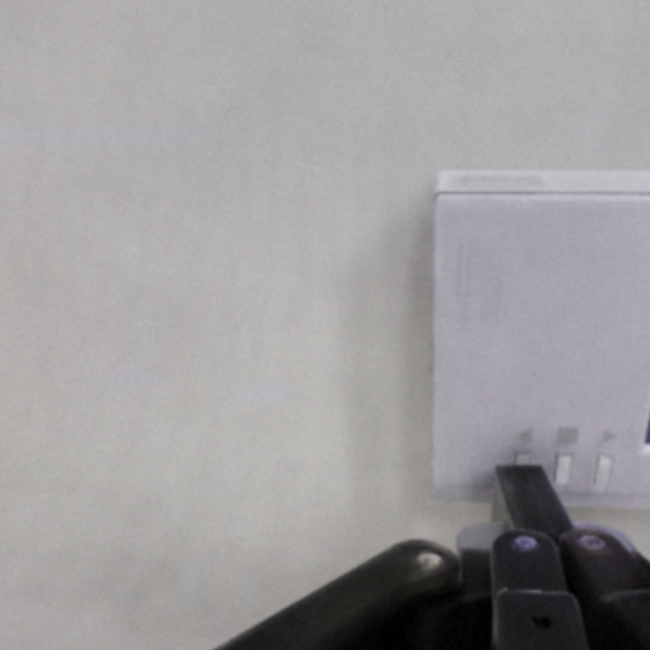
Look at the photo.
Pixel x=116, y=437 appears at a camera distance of 214 mm.
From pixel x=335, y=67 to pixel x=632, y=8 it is 65 mm.
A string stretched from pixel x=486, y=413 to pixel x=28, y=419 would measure 140 mm.
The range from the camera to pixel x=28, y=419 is 217 mm.
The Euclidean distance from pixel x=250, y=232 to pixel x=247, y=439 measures 63 mm.
